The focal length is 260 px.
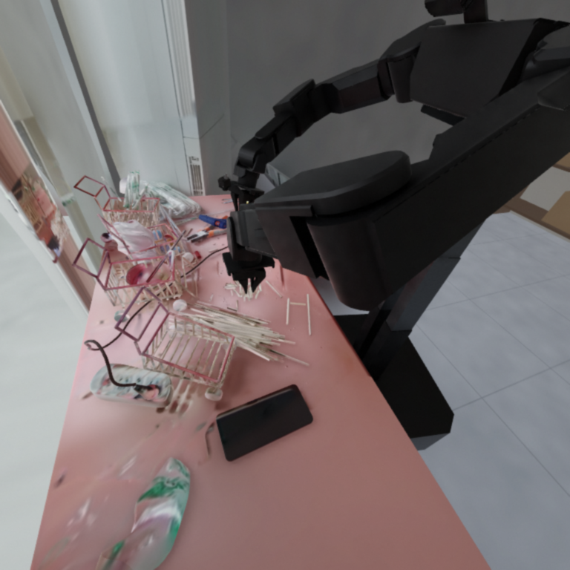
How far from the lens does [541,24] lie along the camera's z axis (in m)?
0.328

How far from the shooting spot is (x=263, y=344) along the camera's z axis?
570mm

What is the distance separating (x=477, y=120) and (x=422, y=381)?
114.1 cm

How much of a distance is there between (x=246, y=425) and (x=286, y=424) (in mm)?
69

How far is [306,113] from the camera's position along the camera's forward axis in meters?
0.814

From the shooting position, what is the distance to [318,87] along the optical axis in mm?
810

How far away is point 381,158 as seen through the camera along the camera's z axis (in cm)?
20.4

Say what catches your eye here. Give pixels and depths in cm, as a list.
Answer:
- dark cord (109,370): 37.2 cm
- black phone (244,433): 43.4 cm
- pink frame stick cart (178,331): 53.0 cm

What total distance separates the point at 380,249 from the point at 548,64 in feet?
1.082

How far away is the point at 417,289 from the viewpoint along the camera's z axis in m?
0.743

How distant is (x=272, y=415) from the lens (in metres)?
0.460

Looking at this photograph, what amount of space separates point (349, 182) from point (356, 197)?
0.014 meters

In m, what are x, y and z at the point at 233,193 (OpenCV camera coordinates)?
(-0.156, -0.277, 0.781)

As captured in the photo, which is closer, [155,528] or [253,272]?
[155,528]

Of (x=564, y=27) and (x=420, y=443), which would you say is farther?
(x=420, y=443)

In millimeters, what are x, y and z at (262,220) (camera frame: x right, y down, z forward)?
(-26, -75, 298)

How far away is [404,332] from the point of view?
88.7cm

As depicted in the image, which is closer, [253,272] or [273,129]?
[253,272]
